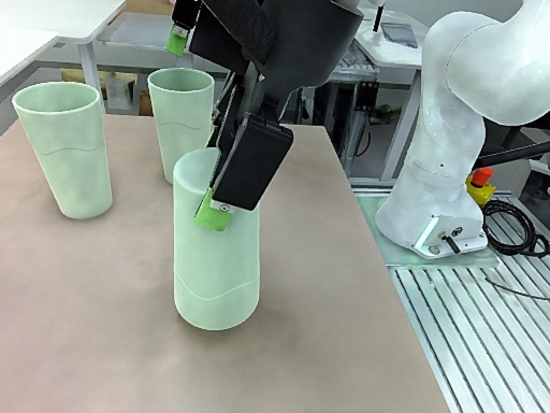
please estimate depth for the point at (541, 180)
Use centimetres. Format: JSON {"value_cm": 101.8}
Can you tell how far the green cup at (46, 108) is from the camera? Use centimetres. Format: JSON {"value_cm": 45.3}
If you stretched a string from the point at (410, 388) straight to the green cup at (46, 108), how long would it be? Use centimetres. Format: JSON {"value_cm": 52.5}
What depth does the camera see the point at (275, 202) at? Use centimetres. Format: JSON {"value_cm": 57.0}
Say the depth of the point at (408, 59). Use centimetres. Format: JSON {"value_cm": 166.6}
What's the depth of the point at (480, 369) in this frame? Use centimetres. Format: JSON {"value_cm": 55.1}
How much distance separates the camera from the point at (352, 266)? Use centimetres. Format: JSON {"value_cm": 48.4}
